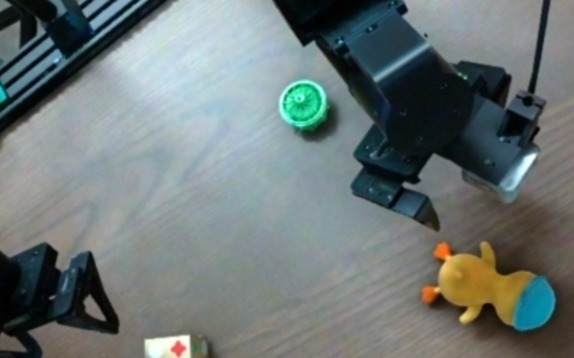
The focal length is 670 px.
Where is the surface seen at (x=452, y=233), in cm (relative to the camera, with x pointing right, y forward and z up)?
(16.5, 66.0, -5.5)

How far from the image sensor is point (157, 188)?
756 mm

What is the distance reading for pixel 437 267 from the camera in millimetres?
655

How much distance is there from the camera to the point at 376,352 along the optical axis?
650 mm

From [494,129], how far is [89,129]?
50.6cm

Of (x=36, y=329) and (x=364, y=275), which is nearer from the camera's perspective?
(x=364, y=275)

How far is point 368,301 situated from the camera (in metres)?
0.664

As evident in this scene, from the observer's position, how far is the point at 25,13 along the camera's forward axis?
1650 millimetres

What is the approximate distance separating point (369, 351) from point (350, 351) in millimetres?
20

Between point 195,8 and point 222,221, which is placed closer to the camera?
point 222,221

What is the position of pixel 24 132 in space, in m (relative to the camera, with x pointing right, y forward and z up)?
(-0.321, 0.822, 0.056)

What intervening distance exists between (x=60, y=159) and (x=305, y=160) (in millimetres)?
301

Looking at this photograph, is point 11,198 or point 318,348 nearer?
point 318,348

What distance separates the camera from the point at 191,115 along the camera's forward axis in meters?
0.768

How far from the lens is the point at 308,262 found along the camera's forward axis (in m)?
0.690

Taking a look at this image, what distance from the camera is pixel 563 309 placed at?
616 mm

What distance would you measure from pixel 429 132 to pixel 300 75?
36.2cm
